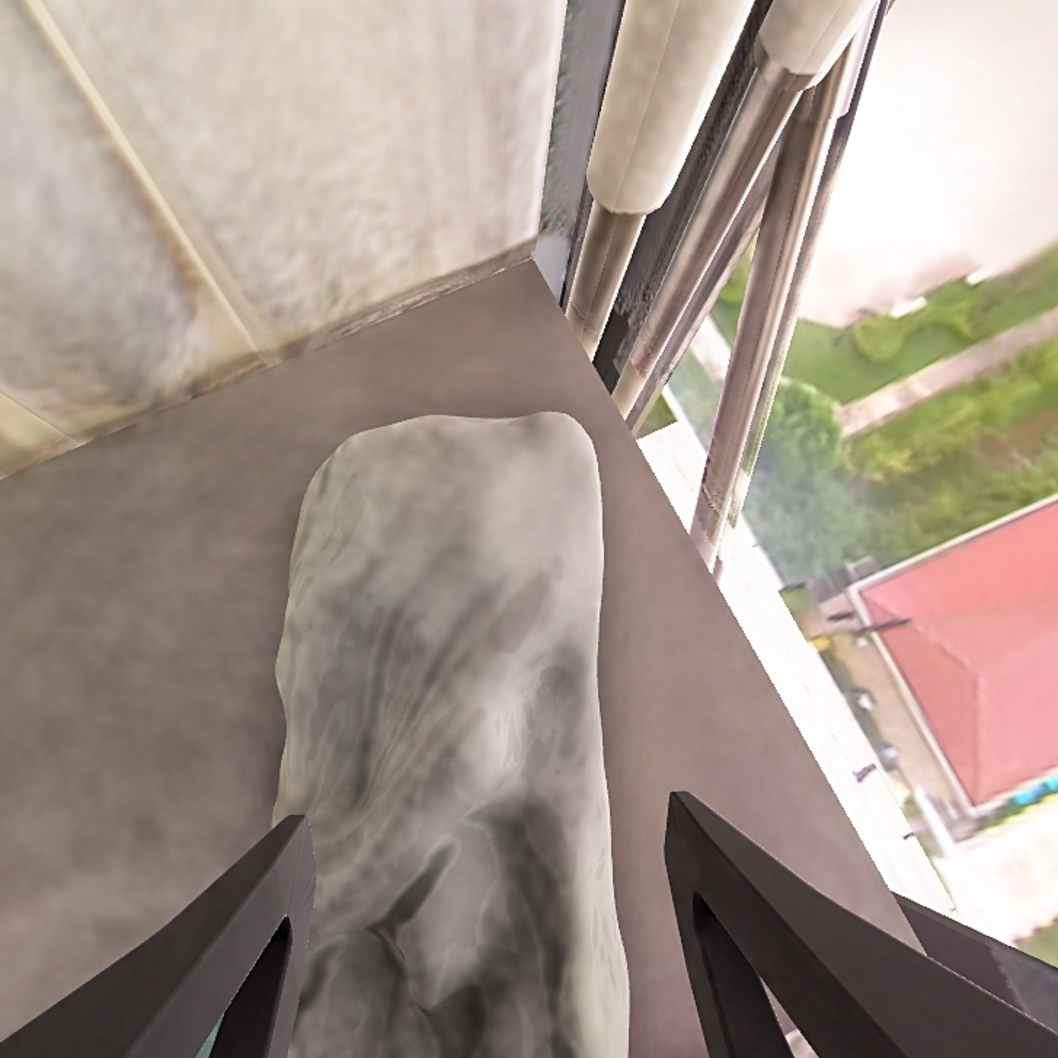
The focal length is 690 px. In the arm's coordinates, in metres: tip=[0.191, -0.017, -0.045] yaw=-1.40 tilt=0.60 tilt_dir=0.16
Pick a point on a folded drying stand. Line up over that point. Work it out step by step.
Folded drying stand: at (645, 111)
Going straight down, the gripper lands at: (486, 796)
Error right in the image ≈ 0.039 m
Error up in the image ≈ 0.151 m
Image right, in the arm's axes = (cos(yaw), sin(yaw)) = (cos(-1.40), sin(-1.40)) = (0.170, -0.985)
Image up, in the arm's axes = (-sin(yaw), cos(yaw)) = (0.985, 0.170)
Move = error right × image right + error up × image up = 0.039 × (0.170, -0.985) + 0.151 × (0.985, 0.170) = (0.155, -0.013) m
Target = tip + move = (0.191, -0.017) + (0.155, -0.013) = (0.346, -0.030) m
Distance to move = √(0.155² + (-0.013)²) = 0.156 m
Lined up already (within 0.02 m)? 0.156 ≥ 0.02, so no
